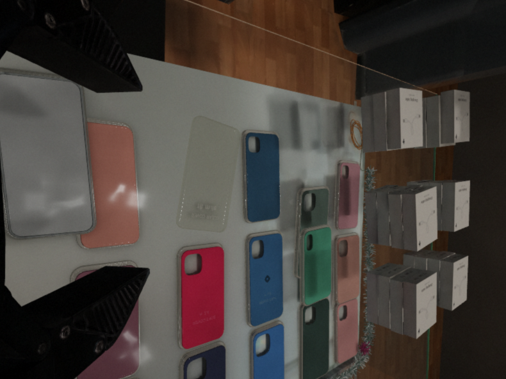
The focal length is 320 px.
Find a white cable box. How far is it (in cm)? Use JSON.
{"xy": [405, 117], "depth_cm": 43.4}
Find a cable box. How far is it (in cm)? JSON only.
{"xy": [383, 278], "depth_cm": 47.4}
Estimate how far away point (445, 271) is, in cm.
52.0
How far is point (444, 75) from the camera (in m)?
1.689
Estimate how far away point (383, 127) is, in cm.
44.1
